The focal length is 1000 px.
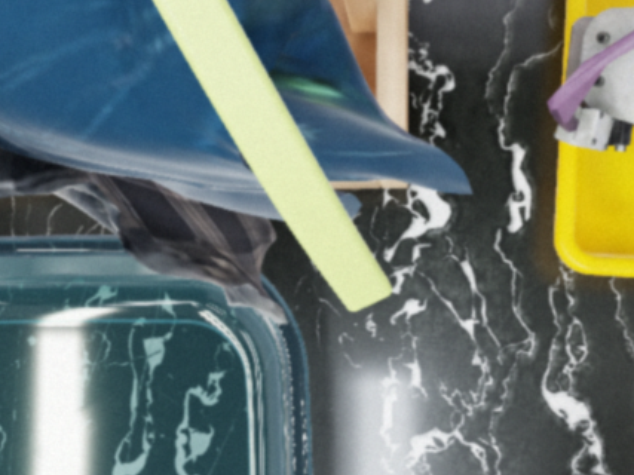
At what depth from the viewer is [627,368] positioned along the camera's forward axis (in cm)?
58.8

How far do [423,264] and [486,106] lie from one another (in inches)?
4.02

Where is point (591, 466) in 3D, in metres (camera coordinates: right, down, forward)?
(0.155, 0.130, 0.586)

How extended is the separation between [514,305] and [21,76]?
0.418 m

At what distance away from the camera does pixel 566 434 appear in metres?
0.589

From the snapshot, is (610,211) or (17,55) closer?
(17,55)

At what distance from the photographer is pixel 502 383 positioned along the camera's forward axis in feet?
1.951

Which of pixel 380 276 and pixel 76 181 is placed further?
pixel 76 181

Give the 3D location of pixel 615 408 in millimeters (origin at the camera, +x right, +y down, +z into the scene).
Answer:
(168, 97, 587)

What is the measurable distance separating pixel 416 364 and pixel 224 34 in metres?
0.456

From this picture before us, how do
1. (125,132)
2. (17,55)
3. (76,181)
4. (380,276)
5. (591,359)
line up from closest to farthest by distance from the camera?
(380,276)
(17,55)
(125,132)
(76,181)
(591,359)

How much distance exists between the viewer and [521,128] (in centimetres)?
60.6

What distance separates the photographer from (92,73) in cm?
23.2

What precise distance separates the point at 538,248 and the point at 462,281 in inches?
1.87

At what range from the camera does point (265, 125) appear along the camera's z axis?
172 millimetres

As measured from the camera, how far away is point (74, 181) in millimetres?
306

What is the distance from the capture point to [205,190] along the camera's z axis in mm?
361

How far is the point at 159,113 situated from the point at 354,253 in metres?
0.073

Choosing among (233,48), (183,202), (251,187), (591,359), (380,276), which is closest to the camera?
(233,48)

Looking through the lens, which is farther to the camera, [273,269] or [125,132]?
[273,269]

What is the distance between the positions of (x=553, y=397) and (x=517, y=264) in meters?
0.078

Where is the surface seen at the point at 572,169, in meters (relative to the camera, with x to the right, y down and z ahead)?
(0.133, -0.035, 0.538)

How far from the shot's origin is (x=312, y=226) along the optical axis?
18.7cm
